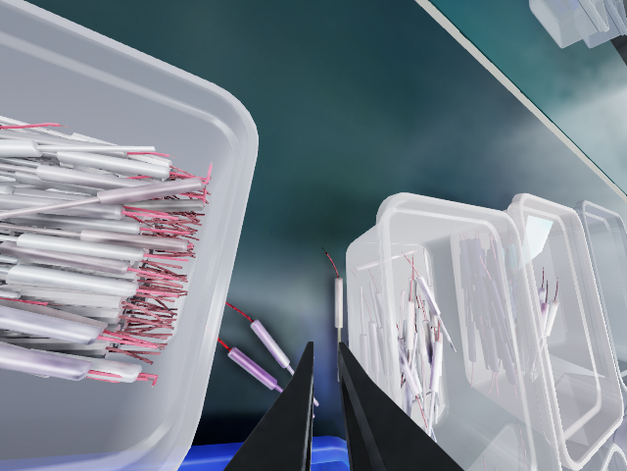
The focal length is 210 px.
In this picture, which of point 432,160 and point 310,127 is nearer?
point 310,127

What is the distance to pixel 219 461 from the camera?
94 millimetres

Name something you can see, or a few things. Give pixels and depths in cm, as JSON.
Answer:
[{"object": "clear box", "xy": [578, 396], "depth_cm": 19.6}, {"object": "cylindrical components", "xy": [56, 301], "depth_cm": 8.1}, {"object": "cylindrical component", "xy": [338, 324], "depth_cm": 15.2}]

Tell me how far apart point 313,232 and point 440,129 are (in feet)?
0.725

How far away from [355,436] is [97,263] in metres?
0.124

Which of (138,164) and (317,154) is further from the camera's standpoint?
(317,154)

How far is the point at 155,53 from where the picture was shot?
0.137m

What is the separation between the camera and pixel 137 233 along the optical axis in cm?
9.1

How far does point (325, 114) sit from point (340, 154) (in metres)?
0.039

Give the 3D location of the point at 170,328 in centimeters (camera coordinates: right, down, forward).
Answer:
(-7.8, 5.1, 11.4)

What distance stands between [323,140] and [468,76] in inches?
11.58

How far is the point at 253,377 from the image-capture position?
0.130 meters

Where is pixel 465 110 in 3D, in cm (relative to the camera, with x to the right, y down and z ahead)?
(21.0, -17.2, 28.5)

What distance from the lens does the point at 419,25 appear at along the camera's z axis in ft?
0.897

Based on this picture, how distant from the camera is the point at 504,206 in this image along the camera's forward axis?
0.285 meters

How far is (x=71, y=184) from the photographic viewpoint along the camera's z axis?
82 millimetres

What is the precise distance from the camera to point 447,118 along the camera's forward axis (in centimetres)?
26.4

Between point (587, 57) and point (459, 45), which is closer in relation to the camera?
point (459, 45)
